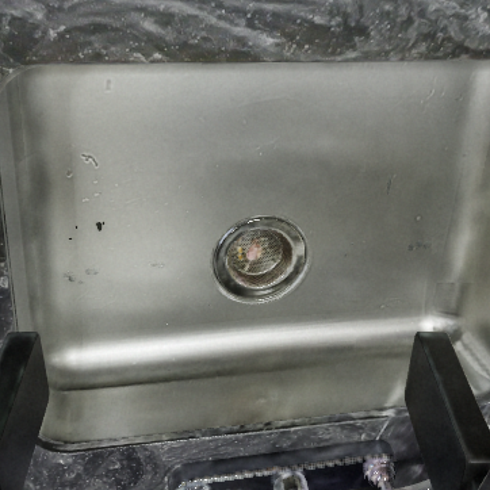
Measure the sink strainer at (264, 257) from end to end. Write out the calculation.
Actual size ~ 10.9 cm
Opposite edges: (214, 257), (304, 257)
Size in the image = 304 - 214 = 90 px
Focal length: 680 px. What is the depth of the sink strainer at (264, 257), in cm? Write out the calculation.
Distance = focal length * actual size / size in the image = 680 * 10.9 / 90 = 82.4 cm
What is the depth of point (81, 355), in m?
0.792
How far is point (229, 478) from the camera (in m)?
0.706
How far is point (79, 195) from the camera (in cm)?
70.8
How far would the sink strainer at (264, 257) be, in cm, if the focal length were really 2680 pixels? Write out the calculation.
Distance = focal length * actual size / size in the image = 2680 * 10.9 / 90 = 324.6 cm
